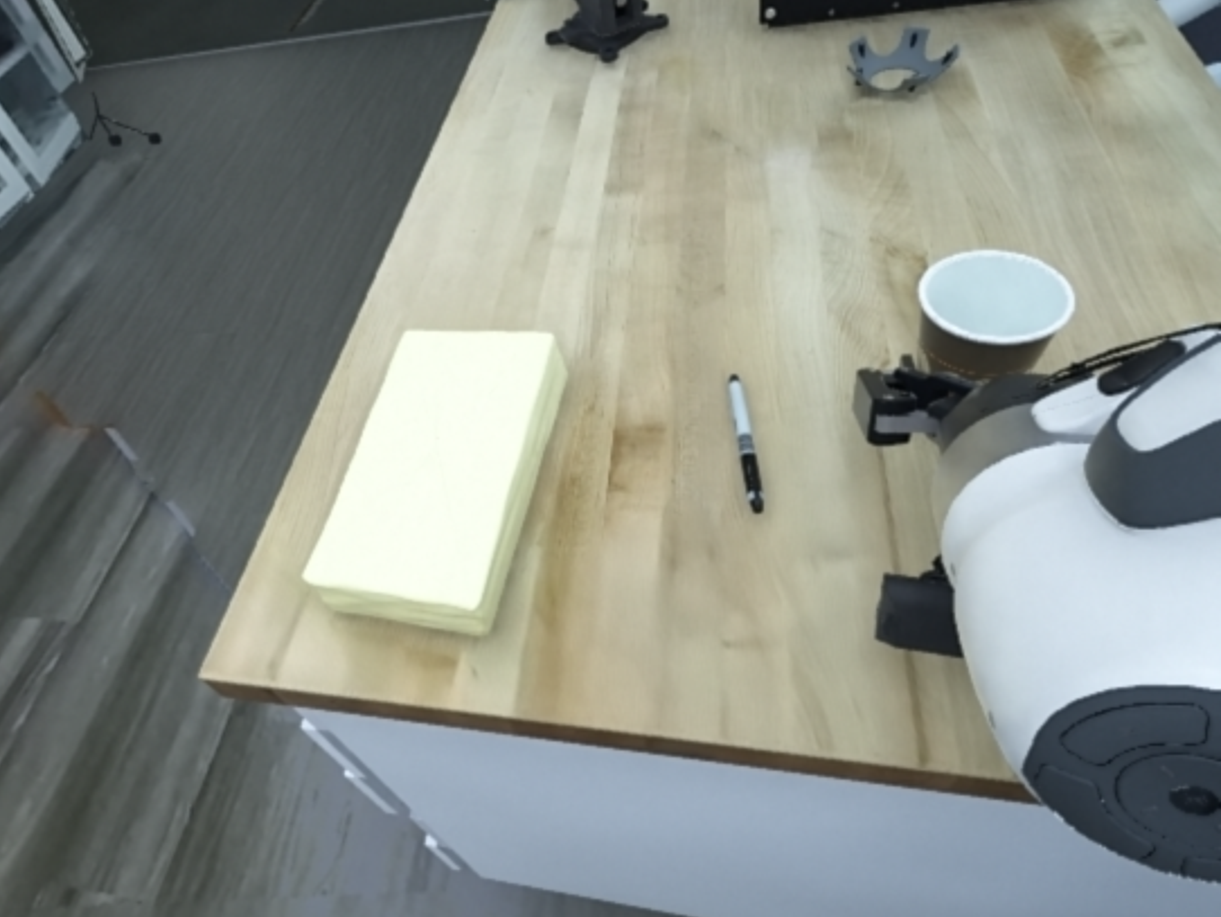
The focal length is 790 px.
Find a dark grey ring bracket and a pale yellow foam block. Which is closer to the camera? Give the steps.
Dark grey ring bracket: at (872, 61), depth ≈ 89.8 cm
Pale yellow foam block: at (485, 438), depth ≈ 59.5 cm
Comparison: 59.5 < 89.8
Answer: pale yellow foam block
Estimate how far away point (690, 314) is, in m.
0.71
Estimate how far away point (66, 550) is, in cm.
190.8
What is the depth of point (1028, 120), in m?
0.79
